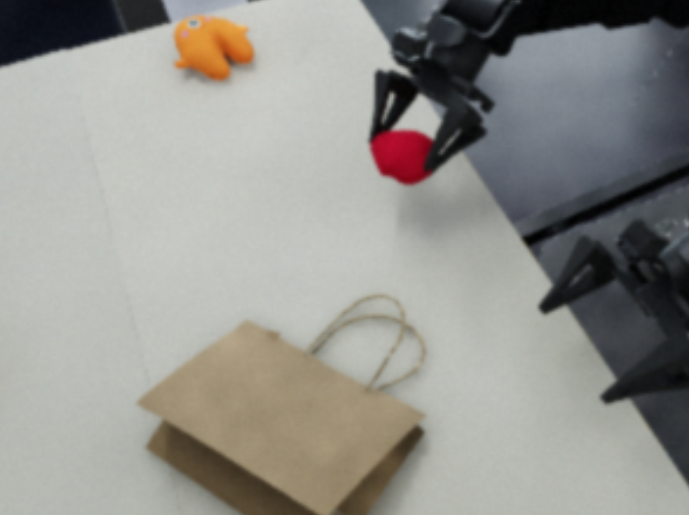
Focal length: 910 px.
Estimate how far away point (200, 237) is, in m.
0.987
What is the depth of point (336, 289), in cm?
92.9
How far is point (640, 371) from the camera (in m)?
0.730
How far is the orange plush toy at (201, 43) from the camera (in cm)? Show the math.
True size ~ 10.7 cm
Opposite edges: (173, 34), (252, 60)
Size in pixels = sqrt((252 - 173)**2 + (60 - 34)**2) = 83 px
Distance = focal length * true size / size in pixels = 910 * 10.7 / 83 = 117.3 cm
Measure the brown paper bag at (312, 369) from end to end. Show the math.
True size ~ 23.4 cm
Opposite edges: (222, 500), (363, 297)
Size in pixels = sqrt((363 - 222)**2 + (500 - 297)**2) = 247 px
